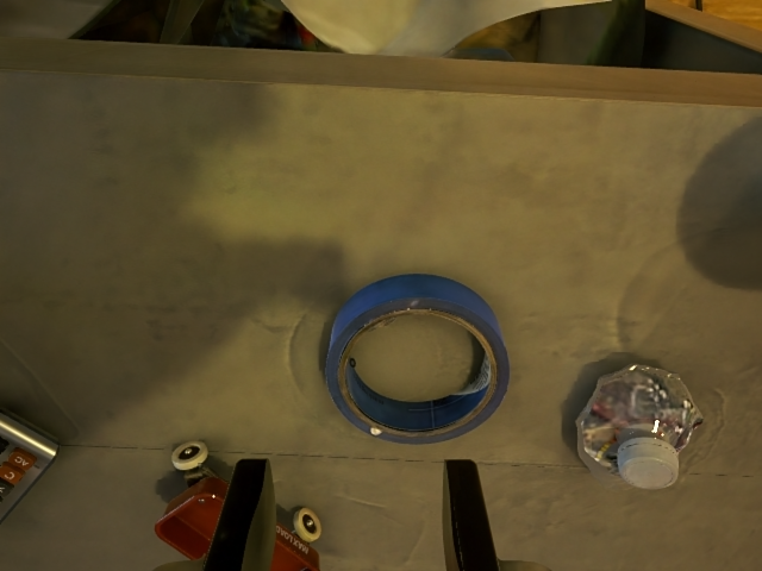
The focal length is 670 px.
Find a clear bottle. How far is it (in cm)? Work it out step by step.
Pixel: (613, 415)
Opposite edges: (580, 457), (685, 384)
Size in the image = √((685 − 580)² + (457 − 384)²) = 128 px
Physical size ≈ 7.0 cm
Distance = focal length × physical size / size in the image = 670 × 7.0 / 128 = 36.6 cm
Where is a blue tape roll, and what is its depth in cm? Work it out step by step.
Pixel: (424, 287)
Opposite edges: (327, 359), (508, 359)
Size in the image = 508 − 327 = 181 px
Physical size ≈ 9.2 cm
Distance = focal length × physical size / size in the image = 670 × 9.2 / 181 = 34.1 cm
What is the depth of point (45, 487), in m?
0.421
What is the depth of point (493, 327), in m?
0.329
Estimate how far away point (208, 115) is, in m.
0.304
